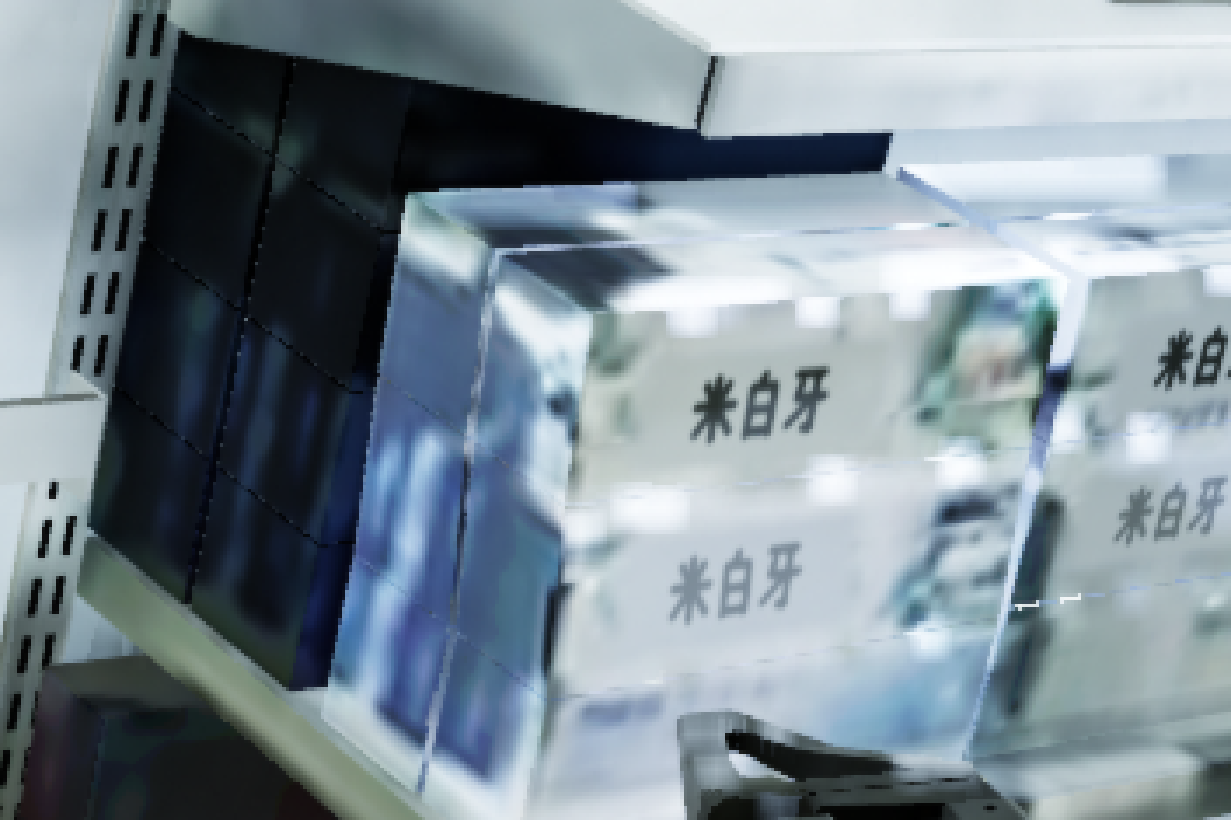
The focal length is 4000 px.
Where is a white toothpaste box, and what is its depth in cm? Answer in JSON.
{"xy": [768, 350], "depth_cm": 133.8}
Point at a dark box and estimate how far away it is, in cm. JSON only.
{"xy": [134, 462], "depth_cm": 148.1}
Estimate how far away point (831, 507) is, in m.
1.388
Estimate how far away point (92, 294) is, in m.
1.462
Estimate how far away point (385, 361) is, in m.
1.360
